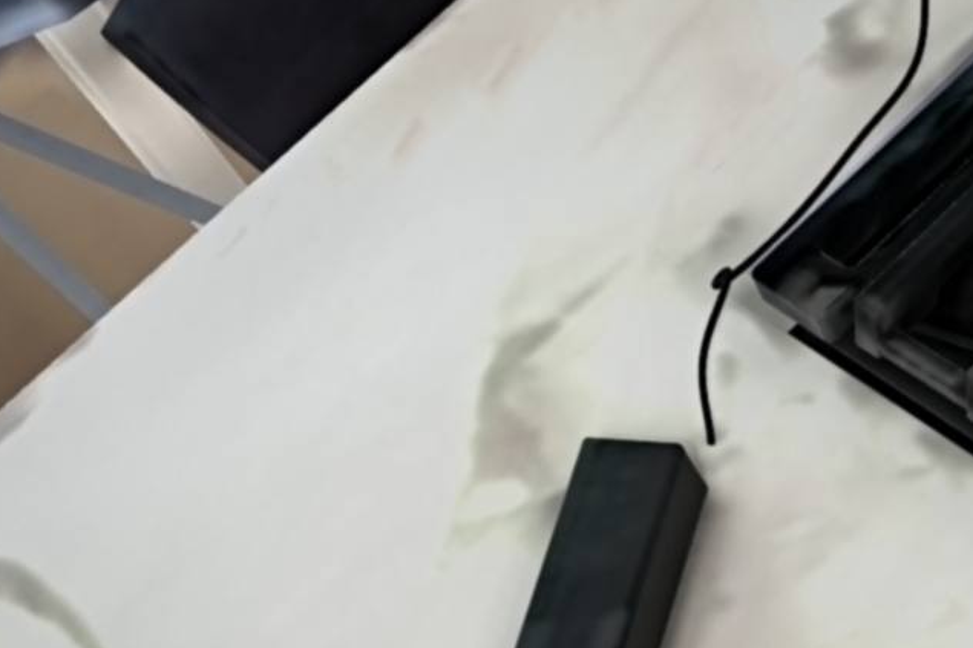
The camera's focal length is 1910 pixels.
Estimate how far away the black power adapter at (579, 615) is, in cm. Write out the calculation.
Physical span ≈ 5.3 cm
Edges: (530, 601), (662, 641)
Apparent span = √((662 - 530)² + (641 - 601)²) = 138 px
Distance from the camera = focal length × physical span / apparent span = 1910 × 5.3 / 138 = 73.4 cm
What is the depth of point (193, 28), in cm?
109.1
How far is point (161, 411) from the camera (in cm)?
93.3
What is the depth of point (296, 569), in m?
0.843
